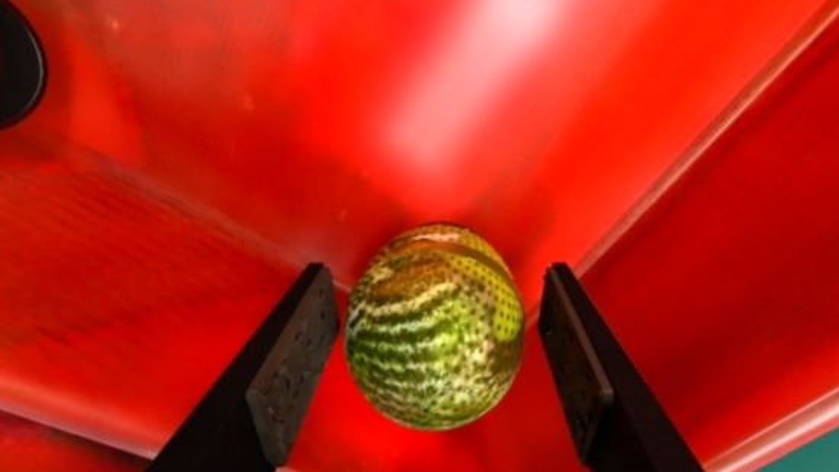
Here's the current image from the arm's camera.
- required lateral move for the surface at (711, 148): right
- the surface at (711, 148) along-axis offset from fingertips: 25 millimeters
